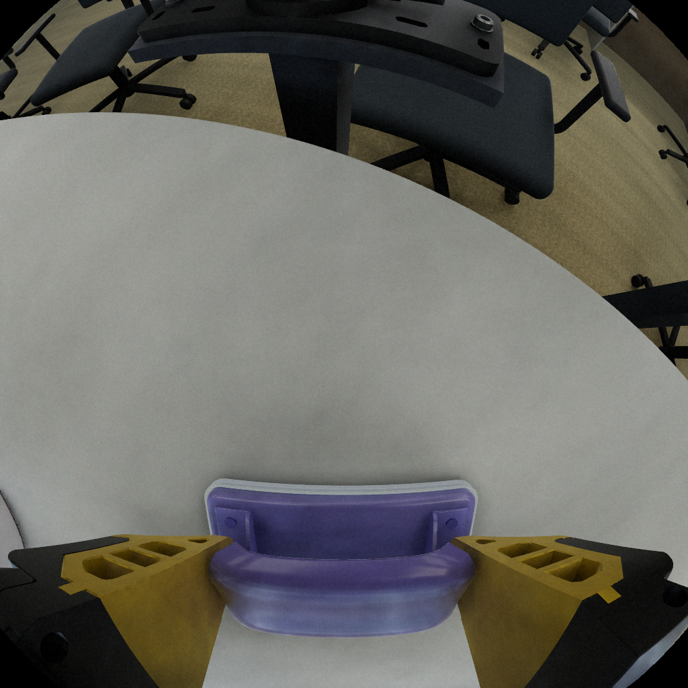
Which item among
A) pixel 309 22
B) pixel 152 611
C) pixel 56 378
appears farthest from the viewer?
pixel 56 378

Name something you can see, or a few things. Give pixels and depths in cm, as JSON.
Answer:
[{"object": "purple hole punch", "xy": [277, 568], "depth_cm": 5.7}]

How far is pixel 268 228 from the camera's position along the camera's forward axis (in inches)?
4.24

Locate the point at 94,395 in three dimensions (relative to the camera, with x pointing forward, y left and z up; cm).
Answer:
(10.4, 11.2, -2.3)

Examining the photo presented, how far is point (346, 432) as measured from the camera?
108 millimetres

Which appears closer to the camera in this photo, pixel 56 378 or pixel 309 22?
pixel 309 22

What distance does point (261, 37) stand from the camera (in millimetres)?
91

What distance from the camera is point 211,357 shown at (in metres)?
0.107

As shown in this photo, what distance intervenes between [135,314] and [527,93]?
0.892m

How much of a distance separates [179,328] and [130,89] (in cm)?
157.1

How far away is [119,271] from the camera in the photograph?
4.15 inches

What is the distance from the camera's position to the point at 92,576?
3.1 cm

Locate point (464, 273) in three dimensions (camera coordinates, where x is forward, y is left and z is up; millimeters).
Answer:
(110, -46, 27)

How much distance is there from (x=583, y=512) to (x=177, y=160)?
0.266 m

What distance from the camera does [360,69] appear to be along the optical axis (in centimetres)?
47.9

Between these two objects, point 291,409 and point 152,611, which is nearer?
point 152,611

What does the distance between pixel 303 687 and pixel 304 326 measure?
0.738 feet

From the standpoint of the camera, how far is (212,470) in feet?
0.348
